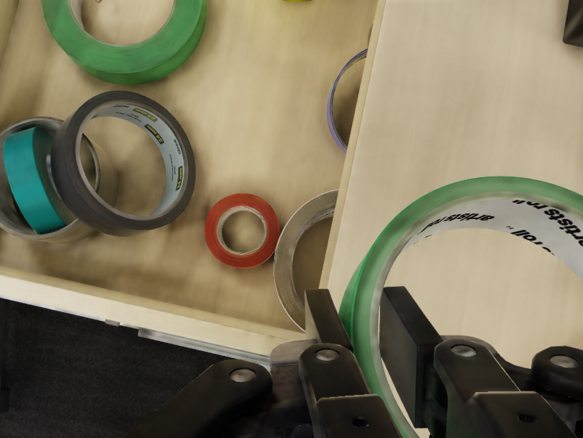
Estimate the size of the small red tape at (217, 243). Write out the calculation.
Real size: about 5.3 cm
Edge pixels: (241, 192), (241, 268)
Apparent size = 268 - 192 = 76 px
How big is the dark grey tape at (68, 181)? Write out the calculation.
Real size: about 9.3 cm
Edge pixels: (89, 98), (154, 229)
Apparent size = sqrt((154 - 89)^2 + (229 - 98)^2) = 146 px
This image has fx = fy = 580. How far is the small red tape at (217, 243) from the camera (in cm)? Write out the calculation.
Distance from the camera = focal length * real size / apparent size = 580 * 5.3 / 76 = 40.4 cm
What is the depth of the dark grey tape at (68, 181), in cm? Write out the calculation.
Distance from the camera = focal length * real size / apparent size = 580 * 9.3 / 146 = 36.9 cm
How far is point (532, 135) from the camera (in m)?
0.28
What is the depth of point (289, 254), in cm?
37.9
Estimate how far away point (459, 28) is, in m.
0.29
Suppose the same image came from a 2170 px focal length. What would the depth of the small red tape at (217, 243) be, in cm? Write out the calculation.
Distance from the camera = focal length * real size / apparent size = 2170 * 5.3 / 76 = 151.3 cm
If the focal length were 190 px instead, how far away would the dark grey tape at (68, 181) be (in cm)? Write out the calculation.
Distance from the camera = focal length * real size / apparent size = 190 * 9.3 / 146 = 12.1 cm
